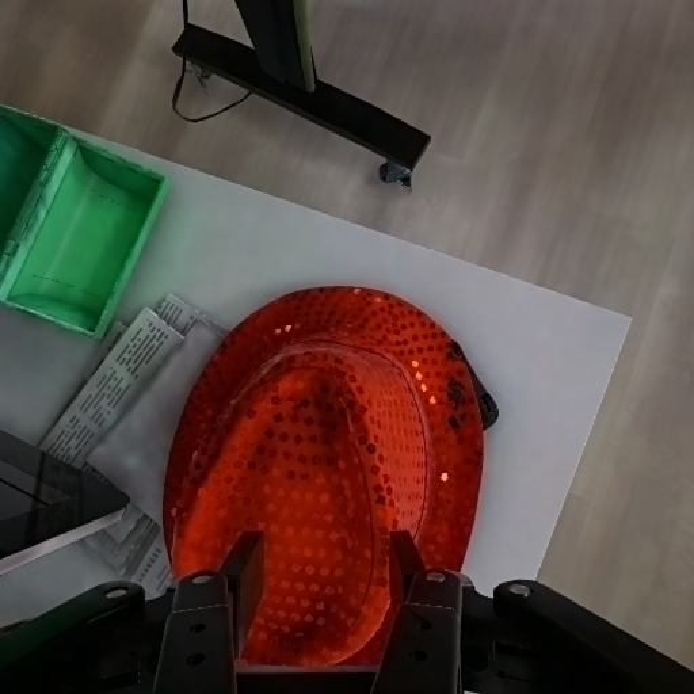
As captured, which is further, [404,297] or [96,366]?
[96,366]

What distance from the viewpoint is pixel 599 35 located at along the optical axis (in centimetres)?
94.5

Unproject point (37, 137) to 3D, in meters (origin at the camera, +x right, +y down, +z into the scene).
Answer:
(-0.259, -0.175, 0.357)

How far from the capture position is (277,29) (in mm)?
734

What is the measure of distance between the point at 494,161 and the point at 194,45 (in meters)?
0.70

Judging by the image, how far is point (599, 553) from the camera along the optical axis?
2.694ft

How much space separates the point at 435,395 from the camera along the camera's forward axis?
29.2 centimetres

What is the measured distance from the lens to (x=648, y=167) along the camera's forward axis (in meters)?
0.90

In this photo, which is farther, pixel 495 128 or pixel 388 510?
pixel 495 128

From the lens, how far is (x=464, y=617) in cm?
9.7

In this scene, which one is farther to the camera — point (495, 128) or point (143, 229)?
point (495, 128)

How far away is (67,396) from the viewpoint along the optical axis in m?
0.36

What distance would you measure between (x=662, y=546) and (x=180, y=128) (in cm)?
140.4

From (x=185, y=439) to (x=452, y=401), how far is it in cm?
19.1

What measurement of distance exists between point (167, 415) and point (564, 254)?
86.4 cm

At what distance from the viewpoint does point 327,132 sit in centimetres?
101.6

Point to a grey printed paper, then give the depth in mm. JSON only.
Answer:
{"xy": [109, 552], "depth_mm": 330}

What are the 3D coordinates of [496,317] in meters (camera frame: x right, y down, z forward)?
(0.111, -0.022, 0.316)
